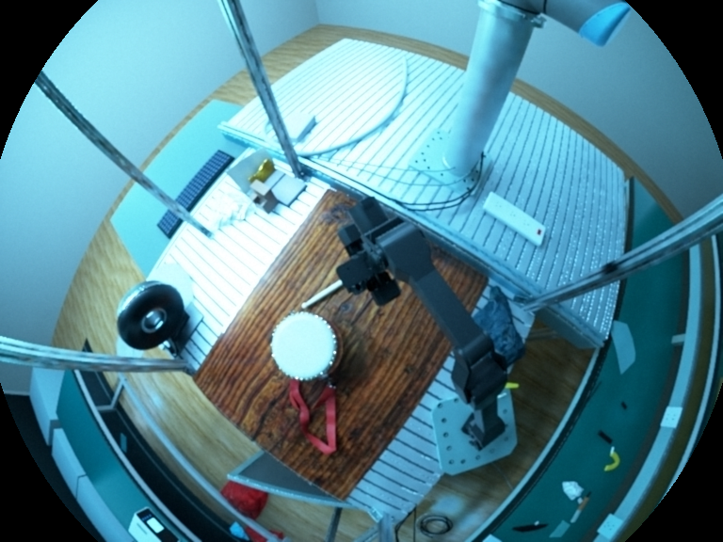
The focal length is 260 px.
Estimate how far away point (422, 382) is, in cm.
65.3
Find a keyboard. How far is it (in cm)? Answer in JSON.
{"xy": [189, 193], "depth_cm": 90.5}
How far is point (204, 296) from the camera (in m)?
0.765
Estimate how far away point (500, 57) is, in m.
0.343
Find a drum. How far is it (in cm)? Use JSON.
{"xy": [297, 338], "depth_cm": 59.1}
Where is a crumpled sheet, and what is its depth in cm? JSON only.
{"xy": [228, 204], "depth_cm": 82.7}
